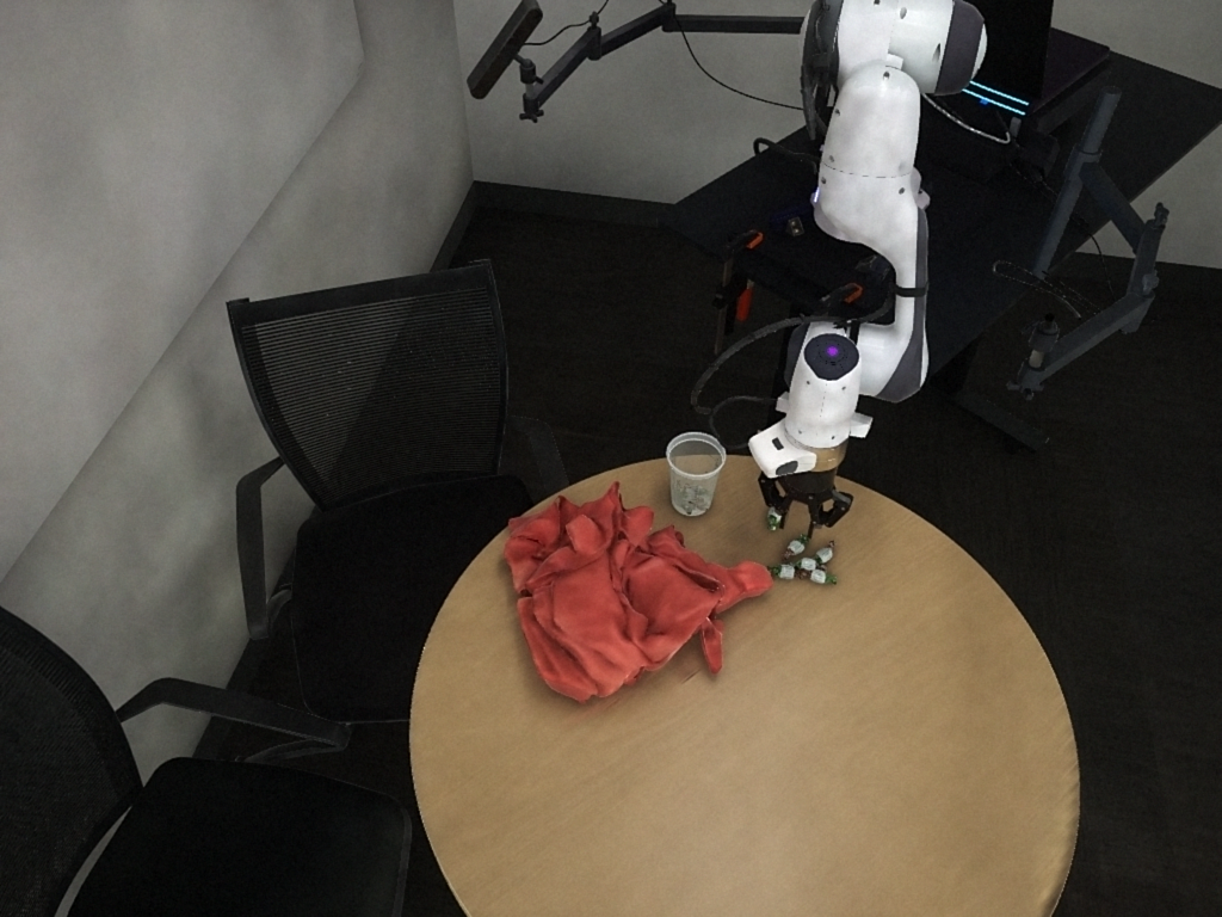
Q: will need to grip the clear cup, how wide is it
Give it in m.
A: 0.08 m
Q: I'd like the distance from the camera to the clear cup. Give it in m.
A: 1.49 m
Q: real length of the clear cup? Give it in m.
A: 0.14 m
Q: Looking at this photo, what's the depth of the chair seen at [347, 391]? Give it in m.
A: 1.73 m
